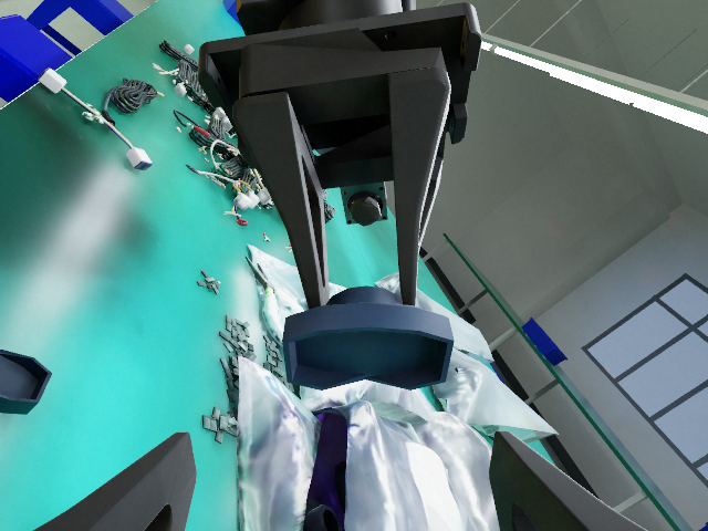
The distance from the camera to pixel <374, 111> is 16.9 centimetres.
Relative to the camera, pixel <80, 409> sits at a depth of 26.0 centimetres.
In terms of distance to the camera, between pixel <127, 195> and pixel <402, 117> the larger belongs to pixel <127, 195>.
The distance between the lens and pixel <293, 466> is 32.5 centimetres.
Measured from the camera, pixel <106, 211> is 41.2 centimetres away.
